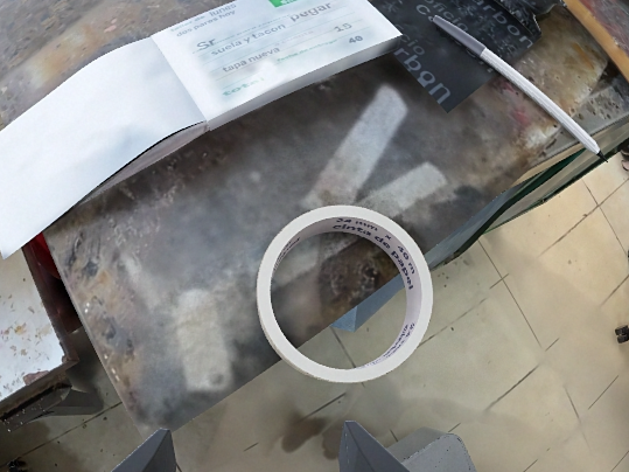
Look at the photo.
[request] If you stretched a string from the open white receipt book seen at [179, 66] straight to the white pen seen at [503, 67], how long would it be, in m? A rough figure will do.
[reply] Approximately 0.25m.
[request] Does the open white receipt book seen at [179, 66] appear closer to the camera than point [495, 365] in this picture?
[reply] Yes.
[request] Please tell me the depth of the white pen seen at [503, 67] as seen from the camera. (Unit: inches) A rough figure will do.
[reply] Approximately 12in.
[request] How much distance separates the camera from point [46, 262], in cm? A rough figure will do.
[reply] Approximately 67cm.
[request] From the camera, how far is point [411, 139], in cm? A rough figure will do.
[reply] Approximately 29cm.
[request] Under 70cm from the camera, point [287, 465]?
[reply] No.
